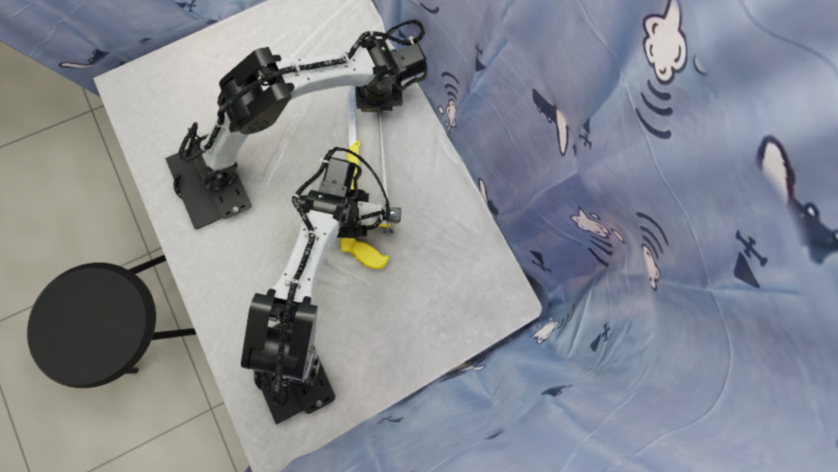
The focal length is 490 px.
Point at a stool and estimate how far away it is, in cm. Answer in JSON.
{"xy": [80, 335], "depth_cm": 130.7}
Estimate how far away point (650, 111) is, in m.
0.541
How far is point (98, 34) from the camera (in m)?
1.084
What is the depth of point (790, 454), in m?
0.407
